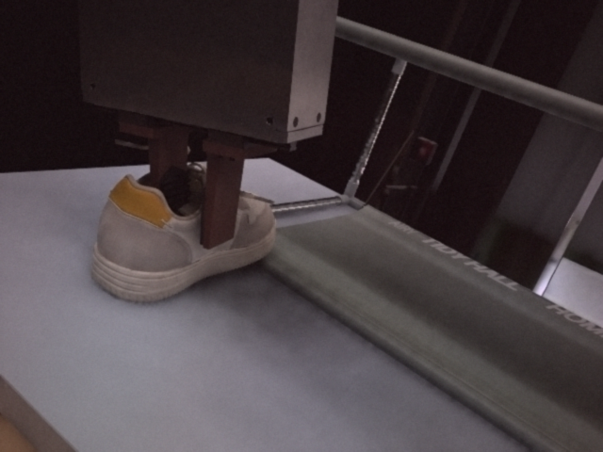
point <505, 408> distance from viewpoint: 338 millimetres
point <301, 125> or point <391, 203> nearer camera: point <301, 125>
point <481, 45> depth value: 2031 millimetres
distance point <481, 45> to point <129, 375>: 2059 millimetres
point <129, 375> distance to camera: 271 millimetres
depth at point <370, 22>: 1728 millimetres
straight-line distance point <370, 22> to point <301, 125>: 1580 millimetres
